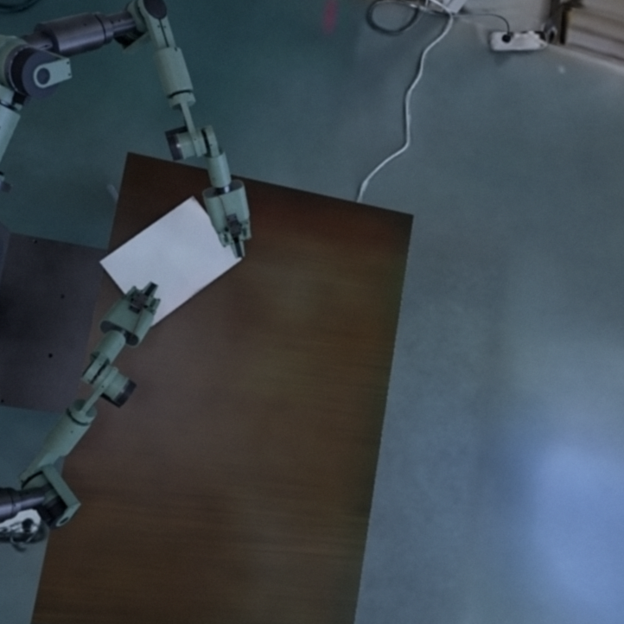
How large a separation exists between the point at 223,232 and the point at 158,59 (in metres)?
0.426

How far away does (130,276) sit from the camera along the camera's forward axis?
181.1 cm

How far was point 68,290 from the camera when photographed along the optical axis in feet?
7.089

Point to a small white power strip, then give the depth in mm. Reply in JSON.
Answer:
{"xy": [496, 45], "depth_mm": 2913}

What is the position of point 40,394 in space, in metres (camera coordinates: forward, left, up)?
(2.116, 0.835, -0.253)

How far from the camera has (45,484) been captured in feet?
4.943

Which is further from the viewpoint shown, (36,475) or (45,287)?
(45,287)

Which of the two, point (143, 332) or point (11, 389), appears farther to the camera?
point (11, 389)

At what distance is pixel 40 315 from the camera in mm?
2137

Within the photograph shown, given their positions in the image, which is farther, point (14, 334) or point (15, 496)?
point (14, 334)

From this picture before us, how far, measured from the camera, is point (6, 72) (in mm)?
1206

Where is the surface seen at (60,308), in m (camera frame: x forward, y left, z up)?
(2.151, 0.788, 0.010)

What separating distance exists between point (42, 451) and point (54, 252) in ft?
2.795

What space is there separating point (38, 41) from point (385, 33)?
6.020 ft

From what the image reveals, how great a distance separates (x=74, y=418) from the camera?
146.7 centimetres

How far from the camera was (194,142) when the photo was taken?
4.919 feet

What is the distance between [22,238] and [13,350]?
1.140 feet

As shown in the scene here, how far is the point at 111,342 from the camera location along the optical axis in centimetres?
150.8
